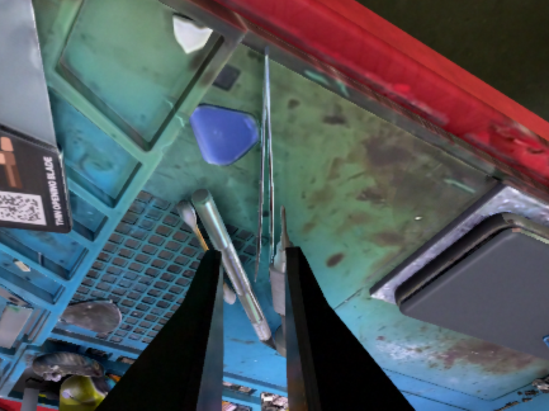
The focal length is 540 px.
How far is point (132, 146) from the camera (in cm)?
19.3
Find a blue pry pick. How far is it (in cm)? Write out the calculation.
Position in the image: (214, 130)
Endpoints: (192, 130), (255, 143)
Span in pixels = sqrt((255 - 192)^2 + (143 - 130)^2) = 64 px
True span ≈ 2.3 cm
Distance = focal length * true span / span in pixels = 540 * 2.3 / 64 = 19.4 cm
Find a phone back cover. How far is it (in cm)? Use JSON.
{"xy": [495, 306], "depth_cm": 25.0}
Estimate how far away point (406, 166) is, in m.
0.21
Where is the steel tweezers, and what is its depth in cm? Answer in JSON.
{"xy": [270, 157], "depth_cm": 19.2}
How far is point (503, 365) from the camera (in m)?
0.33
